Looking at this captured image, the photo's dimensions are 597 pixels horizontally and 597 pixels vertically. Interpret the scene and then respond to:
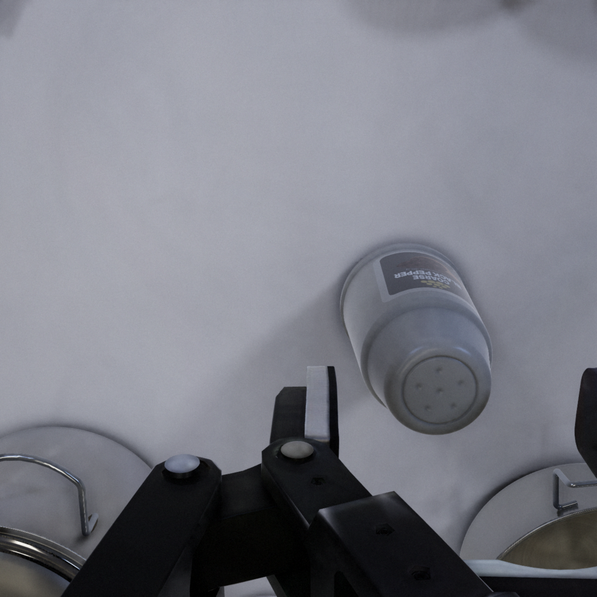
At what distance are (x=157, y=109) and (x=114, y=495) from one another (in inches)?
5.14

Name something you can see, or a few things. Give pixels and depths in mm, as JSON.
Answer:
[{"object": "grey bottle", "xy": [426, 325], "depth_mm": 177}]

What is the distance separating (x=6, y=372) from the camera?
25.3 centimetres

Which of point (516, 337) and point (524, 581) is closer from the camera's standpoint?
point (524, 581)

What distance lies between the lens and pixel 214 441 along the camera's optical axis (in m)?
0.260

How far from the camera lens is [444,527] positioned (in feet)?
0.885

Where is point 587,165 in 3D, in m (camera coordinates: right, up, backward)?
(0.097, 0.044, -0.226)

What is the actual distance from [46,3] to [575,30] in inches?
6.58

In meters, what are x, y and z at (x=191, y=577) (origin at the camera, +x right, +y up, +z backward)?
(-0.017, -0.045, -0.109)

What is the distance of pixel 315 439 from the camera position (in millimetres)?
124

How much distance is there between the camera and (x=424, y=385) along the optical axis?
0.569 feet

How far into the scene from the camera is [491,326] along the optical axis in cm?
24.4

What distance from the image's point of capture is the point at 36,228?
0.774 ft

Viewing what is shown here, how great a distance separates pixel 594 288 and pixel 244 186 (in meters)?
0.128

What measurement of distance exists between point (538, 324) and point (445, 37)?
10.4 centimetres

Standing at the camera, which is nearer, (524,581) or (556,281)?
(524,581)

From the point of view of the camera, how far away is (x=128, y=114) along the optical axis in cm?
22.4

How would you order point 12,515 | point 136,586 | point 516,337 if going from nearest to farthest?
point 136,586, point 12,515, point 516,337
